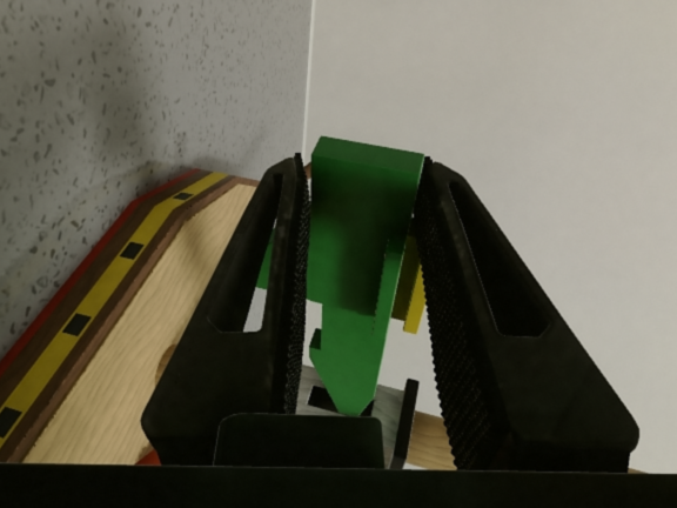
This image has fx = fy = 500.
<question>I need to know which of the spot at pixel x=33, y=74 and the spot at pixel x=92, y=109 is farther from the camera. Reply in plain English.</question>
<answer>The spot at pixel x=92, y=109 is further.</answer>
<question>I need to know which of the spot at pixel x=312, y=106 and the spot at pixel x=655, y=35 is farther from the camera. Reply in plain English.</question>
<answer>The spot at pixel x=312, y=106 is further.</answer>
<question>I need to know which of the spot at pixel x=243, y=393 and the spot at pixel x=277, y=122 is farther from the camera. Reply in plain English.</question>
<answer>The spot at pixel x=277, y=122 is further.</answer>
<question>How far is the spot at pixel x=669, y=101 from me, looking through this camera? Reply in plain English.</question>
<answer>It's about 377 mm away.</answer>
